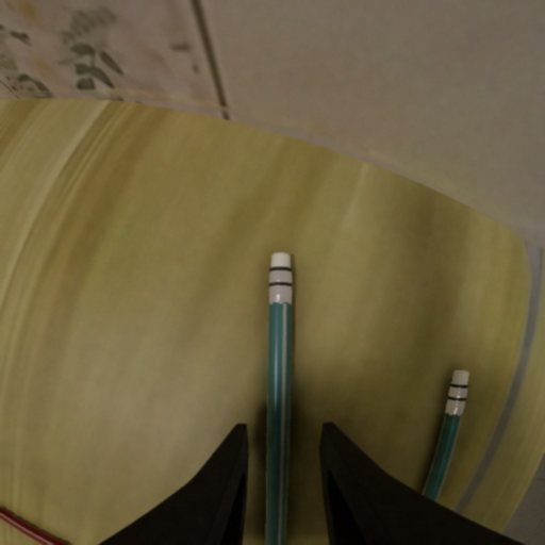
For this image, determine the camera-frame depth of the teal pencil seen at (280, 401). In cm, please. 8.5 centimetres, roughly.
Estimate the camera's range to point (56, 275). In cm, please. Depth: 10.1 centimetres.
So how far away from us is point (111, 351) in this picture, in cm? The depth is 9.4 centimetres.
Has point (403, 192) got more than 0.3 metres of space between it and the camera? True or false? false
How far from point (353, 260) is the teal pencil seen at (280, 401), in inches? Somewhere around 2.2 inches.
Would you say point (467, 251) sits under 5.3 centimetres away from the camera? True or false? false
